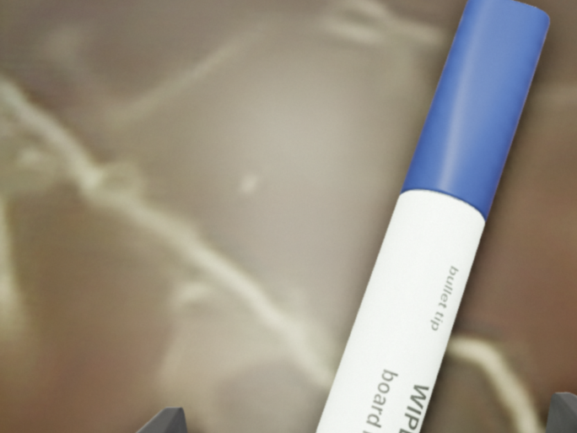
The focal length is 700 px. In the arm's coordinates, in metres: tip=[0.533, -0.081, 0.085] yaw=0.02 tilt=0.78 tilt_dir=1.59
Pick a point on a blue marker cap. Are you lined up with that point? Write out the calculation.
Blue marker cap: at (508, 42)
Going straight down, the gripper lands at: (362, 432)
Gap right in the image ≈ 0.026 m
Gap up in the image ≈ 0.065 m
Image right, in the arm's axes = (cos(yaw), sin(yaw)) = (cos(0.02), sin(0.02)) = (1.000, 0.020)
Image up, in the arm's axes = (-sin(yaw), cos(yaw)) = (-0.020, 1.000)
Move = gap right × image right + gap up × image up = 0.026 × (1.000, 0.020) + 0.065 × (-0.020, 1.000) = (0.025, 0.066) m
Target = tip + move = (0.533, -0.081) + (0.025, 0.066) = (0.558, -0.015) m
Distance to move = √(0.025² + 0.066²) = 0.071 m
Lined up (within 0.02 m)? 0.071 ≥ 0.02, so no
